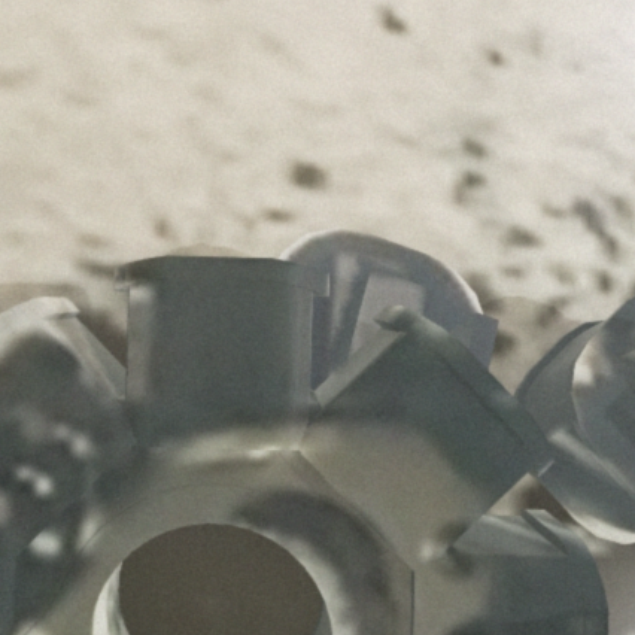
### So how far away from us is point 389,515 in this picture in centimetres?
It's about 10.6 centimeters away.

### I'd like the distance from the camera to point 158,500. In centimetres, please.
Around 10.6 centimeters.

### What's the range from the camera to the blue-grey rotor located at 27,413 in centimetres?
The camera is 10.4 centimeters from the blue-grey rotor located at 27,413.

